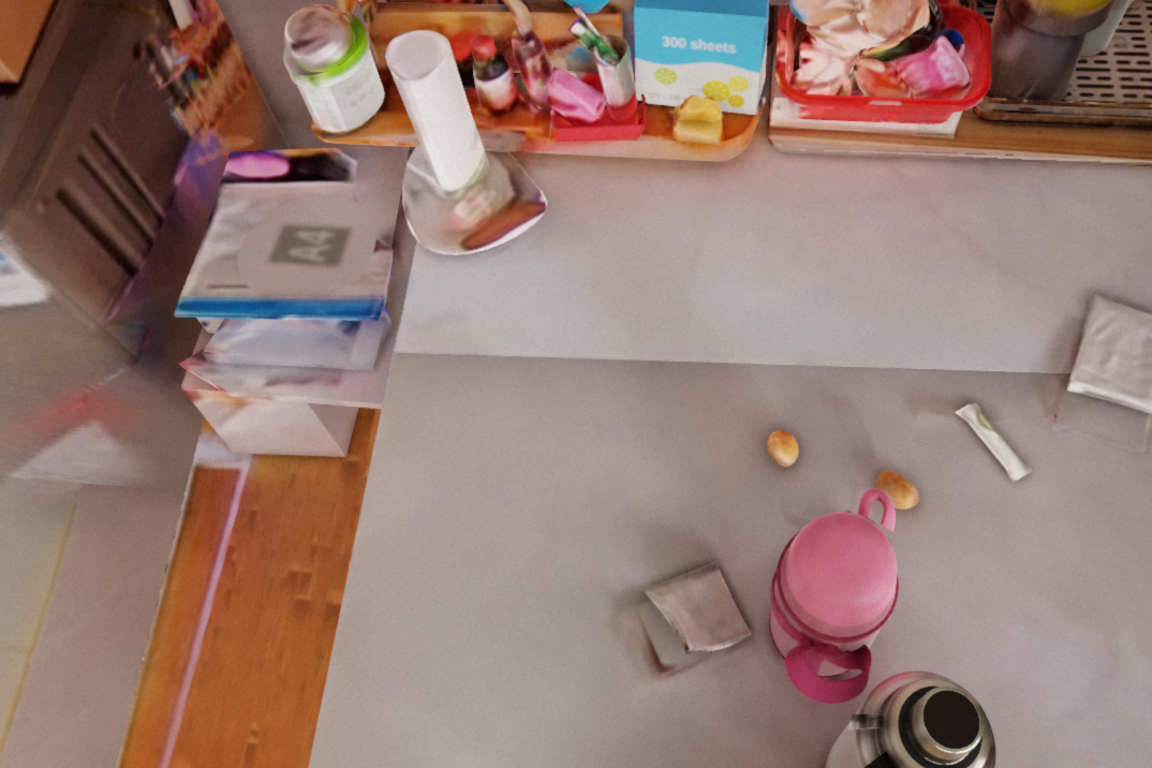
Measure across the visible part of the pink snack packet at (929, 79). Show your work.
True size: about 5.6 cm
Edges: (911, 91), (961, 59)
Apparent size = sqrt((961 - 911)^2 + (91 - 59)^2) = 59 px
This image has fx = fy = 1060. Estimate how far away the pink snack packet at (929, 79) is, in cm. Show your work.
Distance from the camera = focal length * true size / apparent size = 1060 * 5.6 / 59 = 100.6 cm
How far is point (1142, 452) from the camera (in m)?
0.979
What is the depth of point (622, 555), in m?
0.960
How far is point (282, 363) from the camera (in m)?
1.190
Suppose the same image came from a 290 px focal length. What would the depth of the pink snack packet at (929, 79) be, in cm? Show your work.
Distance from the camera = focal length * true size / apparent size = 290 * 5.6 / 59 = 27.5 cm
